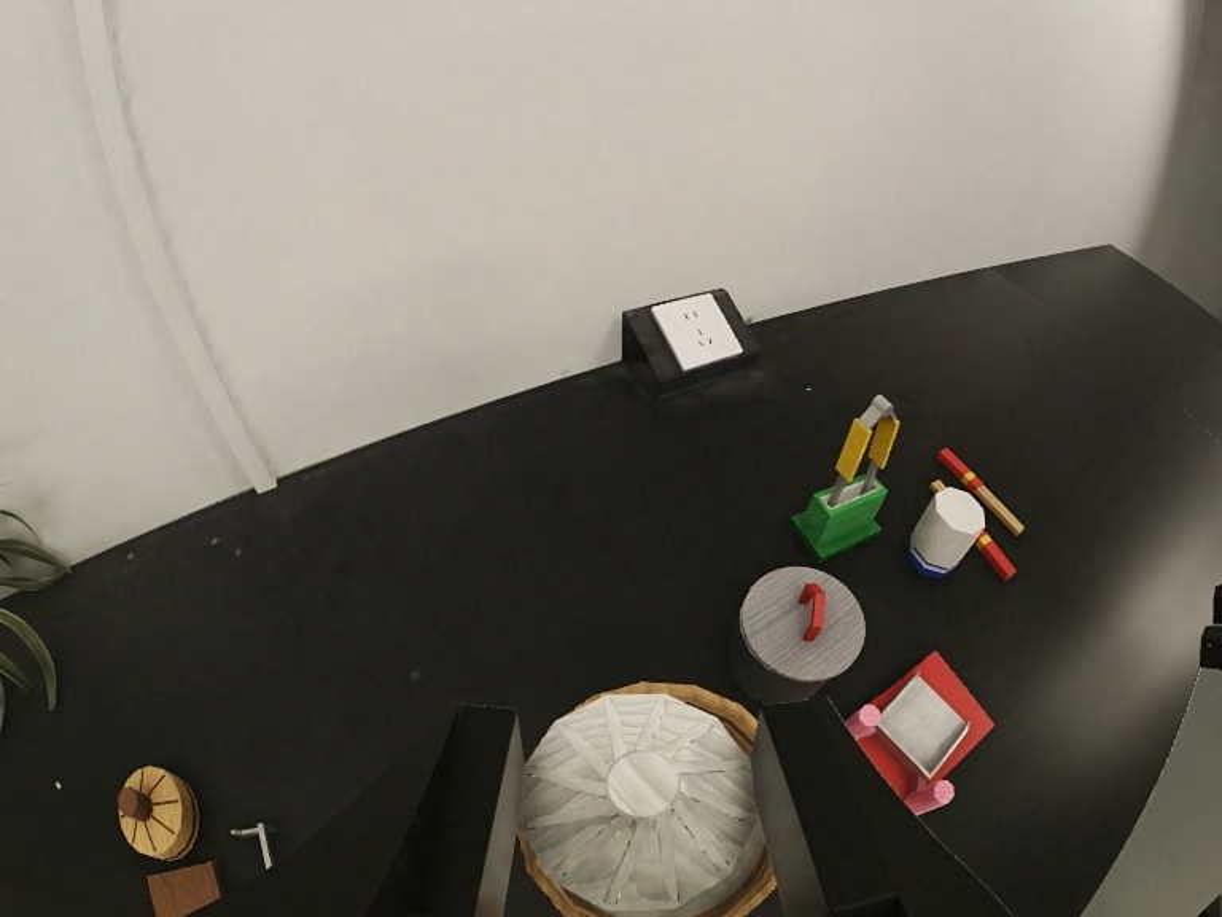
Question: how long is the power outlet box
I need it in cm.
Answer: 16.3

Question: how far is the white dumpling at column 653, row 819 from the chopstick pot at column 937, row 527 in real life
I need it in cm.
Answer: 41.5

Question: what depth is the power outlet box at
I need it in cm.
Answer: 59.0

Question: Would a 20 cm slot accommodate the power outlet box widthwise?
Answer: Yes.

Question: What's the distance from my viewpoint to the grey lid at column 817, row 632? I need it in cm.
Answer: 30.2

